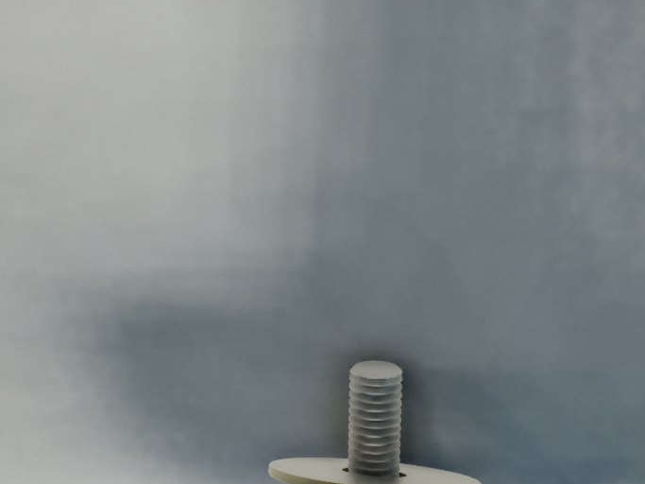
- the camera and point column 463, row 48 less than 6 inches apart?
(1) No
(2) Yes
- 2
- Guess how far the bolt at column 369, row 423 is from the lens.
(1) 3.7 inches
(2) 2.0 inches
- 1
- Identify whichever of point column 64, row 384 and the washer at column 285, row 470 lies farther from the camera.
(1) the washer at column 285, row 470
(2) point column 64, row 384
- 2
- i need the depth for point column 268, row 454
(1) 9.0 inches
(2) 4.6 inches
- 2
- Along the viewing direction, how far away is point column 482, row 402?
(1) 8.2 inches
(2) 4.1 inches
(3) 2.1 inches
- 2
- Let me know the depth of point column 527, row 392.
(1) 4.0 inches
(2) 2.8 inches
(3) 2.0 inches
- 1
